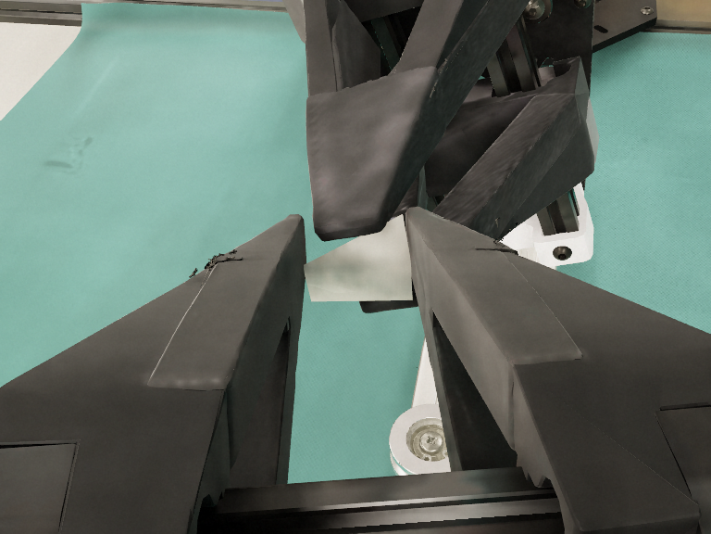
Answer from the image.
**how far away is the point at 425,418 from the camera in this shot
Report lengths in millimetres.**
328

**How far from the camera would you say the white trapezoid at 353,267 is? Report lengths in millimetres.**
158

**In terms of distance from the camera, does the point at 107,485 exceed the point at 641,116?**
No

